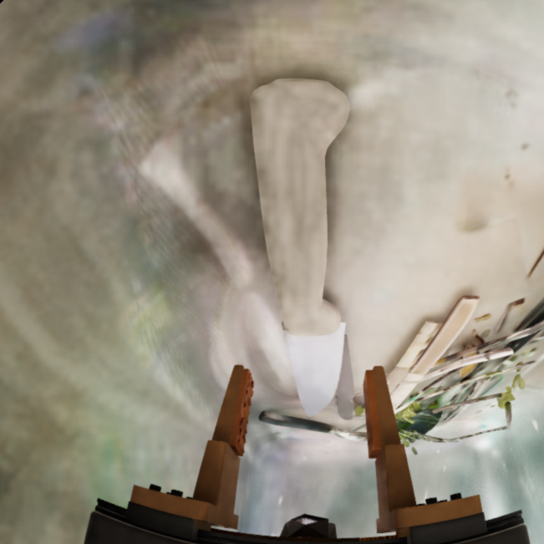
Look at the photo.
Operator: Guess how far the kitchen knife @ (285, 190) is from the lens. Tell me briefly.
Robot: 9.8 cm, roughly.
Operator: Guess how far the point at (145, 185) is from the lens. Tell me briefly.
Robot: 11.4 cm, roughly.
Operator: Guess how far the point at (386, 282) is from the lens. Tell me briefly.
Robot: 15.2 cm, roughly.
